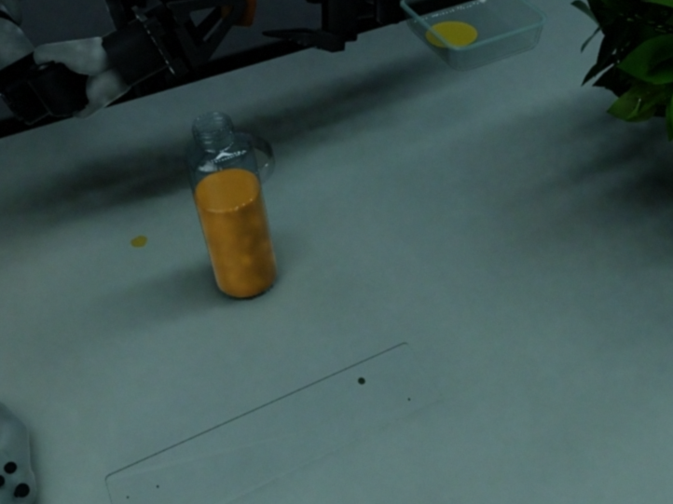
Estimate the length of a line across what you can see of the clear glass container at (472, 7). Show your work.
Actual size ≈ 17.5 cm
Opposite edges: (420, 38), (528, 1)
Apparent size = √((528 − 420)² + (38 − 1)²) = 114 px
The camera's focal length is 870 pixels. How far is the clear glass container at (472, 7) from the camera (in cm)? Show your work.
Depth = focal length × actual size ÷ apparent size = 870 × 17.5 ÷ 114 = 133.6 cm
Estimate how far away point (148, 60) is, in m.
0.88
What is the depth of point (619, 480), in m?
0.76
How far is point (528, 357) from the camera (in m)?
0.86
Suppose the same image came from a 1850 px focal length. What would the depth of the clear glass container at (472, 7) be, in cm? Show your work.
Depth = focal length × actual size ÷ apparent size = 1850 × 17.5 ÷ 114 = 284.0 cm
